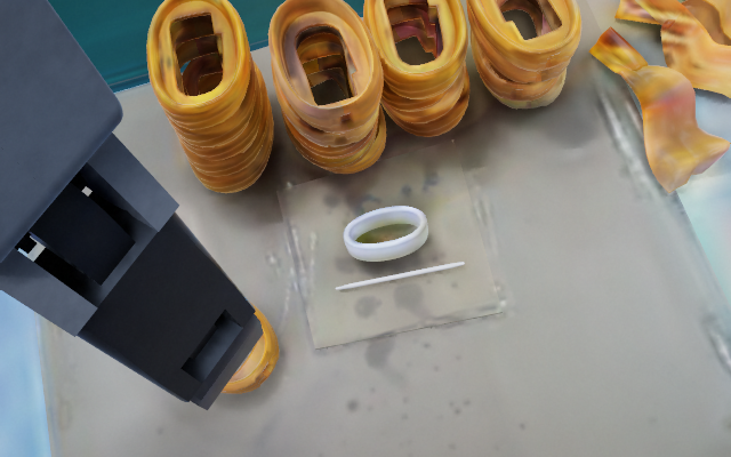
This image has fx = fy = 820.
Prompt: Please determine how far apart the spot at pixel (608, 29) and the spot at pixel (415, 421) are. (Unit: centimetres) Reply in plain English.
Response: Close to 28.8 centimetres.

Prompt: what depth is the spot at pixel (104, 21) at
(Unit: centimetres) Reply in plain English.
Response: I'd say 62.5 centimetres.

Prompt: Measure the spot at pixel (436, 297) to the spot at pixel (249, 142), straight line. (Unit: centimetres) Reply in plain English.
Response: It comes to 15.2 centimetres.

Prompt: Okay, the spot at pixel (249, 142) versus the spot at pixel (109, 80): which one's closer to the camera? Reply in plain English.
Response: The spot at pixel (249, 142), it seems.

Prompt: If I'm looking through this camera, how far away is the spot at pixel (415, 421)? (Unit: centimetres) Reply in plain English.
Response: Around 48.8 centimetres.

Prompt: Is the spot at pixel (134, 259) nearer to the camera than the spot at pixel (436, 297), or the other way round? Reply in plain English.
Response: The spot at pixel (134, 259).

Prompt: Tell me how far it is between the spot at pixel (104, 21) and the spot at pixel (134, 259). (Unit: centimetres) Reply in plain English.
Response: Somewhere around 46.7 centimetres.

